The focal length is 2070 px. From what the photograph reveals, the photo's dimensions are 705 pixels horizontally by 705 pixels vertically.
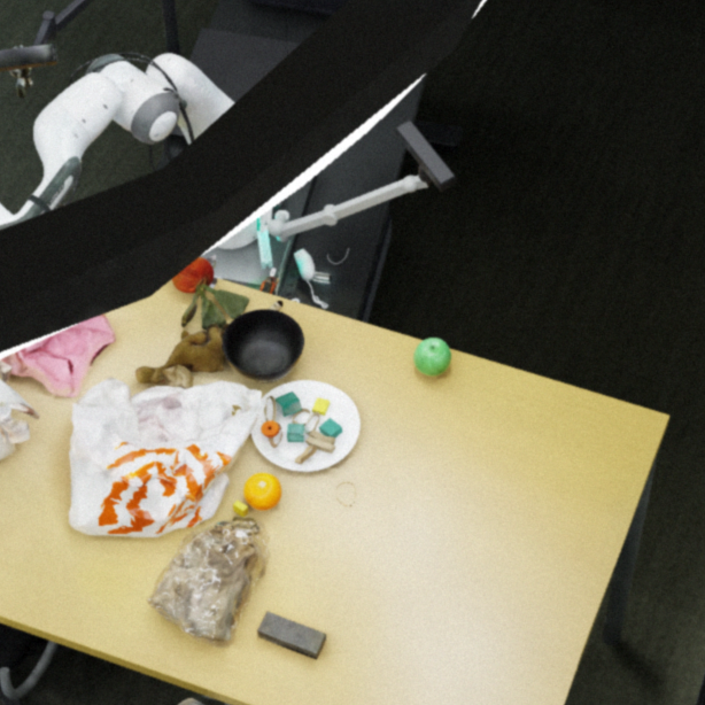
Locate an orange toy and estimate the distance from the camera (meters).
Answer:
[261,485], 4.114 meters

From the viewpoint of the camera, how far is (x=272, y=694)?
391.0 cm

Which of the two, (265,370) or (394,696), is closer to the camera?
(394,696)

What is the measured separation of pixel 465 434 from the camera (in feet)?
13.930

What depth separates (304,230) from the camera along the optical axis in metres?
4.496

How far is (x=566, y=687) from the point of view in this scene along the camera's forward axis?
3.912m

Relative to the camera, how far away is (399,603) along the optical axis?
13.188ft

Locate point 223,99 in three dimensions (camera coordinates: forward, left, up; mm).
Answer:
(4267, 266, 522)

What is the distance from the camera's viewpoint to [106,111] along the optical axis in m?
3.985

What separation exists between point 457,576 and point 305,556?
301 mm

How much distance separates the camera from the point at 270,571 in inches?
160.01

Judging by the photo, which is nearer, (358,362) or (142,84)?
(142,84)

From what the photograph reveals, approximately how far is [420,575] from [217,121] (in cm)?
192.5

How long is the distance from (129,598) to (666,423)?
115.4 centimetres

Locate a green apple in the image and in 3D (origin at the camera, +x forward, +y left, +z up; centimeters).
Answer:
[432,349], at (428.8, -16.5, 0.6)

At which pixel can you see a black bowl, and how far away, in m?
(269,345), 4.377 m

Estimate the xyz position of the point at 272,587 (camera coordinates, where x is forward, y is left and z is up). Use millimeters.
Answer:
(4043, 156, -459)

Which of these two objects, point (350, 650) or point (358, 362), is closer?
point (350, 650)

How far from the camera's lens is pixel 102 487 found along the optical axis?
4.048 m

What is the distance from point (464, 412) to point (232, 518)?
53.4 cm
